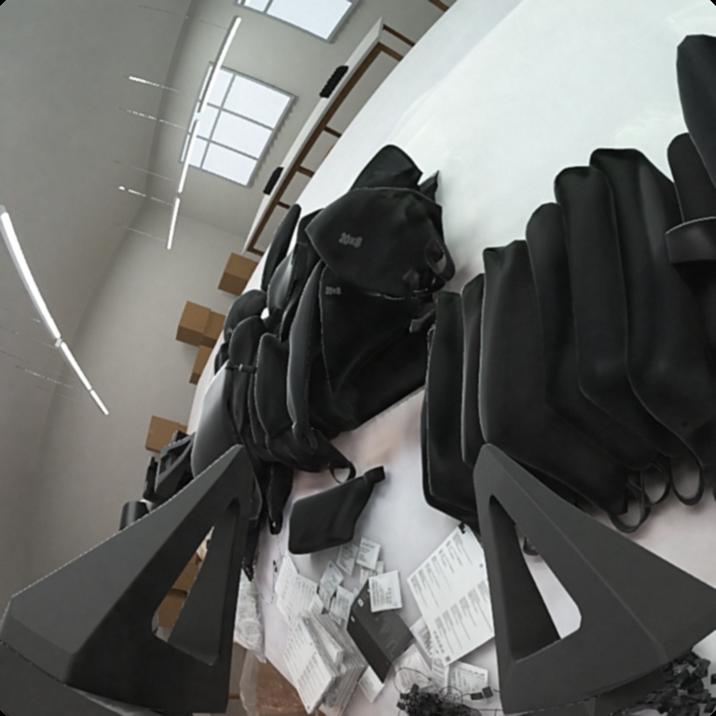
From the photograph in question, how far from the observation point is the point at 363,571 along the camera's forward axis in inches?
13.47

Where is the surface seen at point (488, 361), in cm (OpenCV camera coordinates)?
(7.3, 0.2, 18.5)

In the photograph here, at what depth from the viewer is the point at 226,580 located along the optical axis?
7.3 centimetres

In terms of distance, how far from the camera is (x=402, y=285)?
352 millimetres

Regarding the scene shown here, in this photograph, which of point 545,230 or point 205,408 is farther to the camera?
point 205,408

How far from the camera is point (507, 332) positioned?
0.18 meters

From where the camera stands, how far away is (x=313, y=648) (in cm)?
28.8

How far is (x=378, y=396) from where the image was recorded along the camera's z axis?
419 mm

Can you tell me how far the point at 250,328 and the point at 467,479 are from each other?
0.51 m

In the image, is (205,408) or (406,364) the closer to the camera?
(205,408)

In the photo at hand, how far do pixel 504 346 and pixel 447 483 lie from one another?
10.3cm

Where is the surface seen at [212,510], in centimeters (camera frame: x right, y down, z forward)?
(-3.3, 3.5, 6.9)

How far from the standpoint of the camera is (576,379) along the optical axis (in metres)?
0.15

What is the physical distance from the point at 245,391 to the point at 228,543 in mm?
521

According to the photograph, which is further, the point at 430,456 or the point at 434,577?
the point at 434,577

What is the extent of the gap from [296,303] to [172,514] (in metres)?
0.45

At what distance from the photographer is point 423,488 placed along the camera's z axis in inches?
10.17
